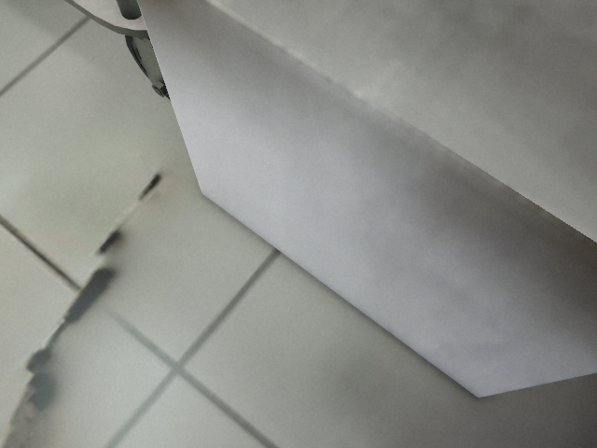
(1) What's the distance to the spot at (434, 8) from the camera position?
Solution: 33.4 cm
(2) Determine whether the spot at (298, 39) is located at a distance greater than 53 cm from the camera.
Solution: Nope
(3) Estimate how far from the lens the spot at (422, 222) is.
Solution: 38.1 cm
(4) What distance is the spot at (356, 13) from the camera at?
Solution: 33.2 cm
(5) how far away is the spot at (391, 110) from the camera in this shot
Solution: 30.9 cm
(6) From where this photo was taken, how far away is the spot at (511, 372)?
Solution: 49.7 cm
